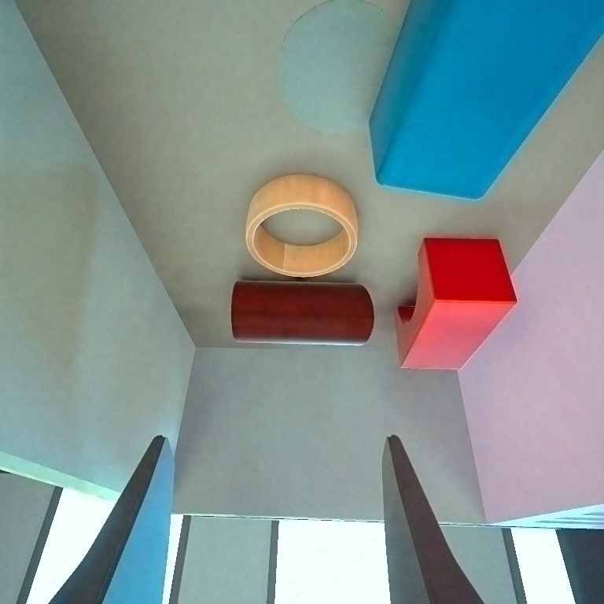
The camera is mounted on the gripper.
Operator: Estimate the distance that separates the dark red cylinder seen at <285, 316> and the red arch block seen at <450, 327>.
Robot: 7 cm.
Operator: Which object lies further away from the lens, the red arch block seen at <450, 327> or the surface at <102, 594>?
Robot: The red arch block seen at <450, 327>.
Operator: Tell which is farther away: the surface at <446, 278> or the surface at <463, 192>.
Robot: The surface at <446, 278>.
Operator: How far from the camera would you say the tan ring seen at <270, 255> is?
Robot: 15 cm.
Operator: Tell me the distance from the viewpoint to the dark red cylinder seen at <285, 316>.
Robot: 17 cm.
Operator: What is the depth value of the surface at <285, 113>?
Robot: 12 cm.
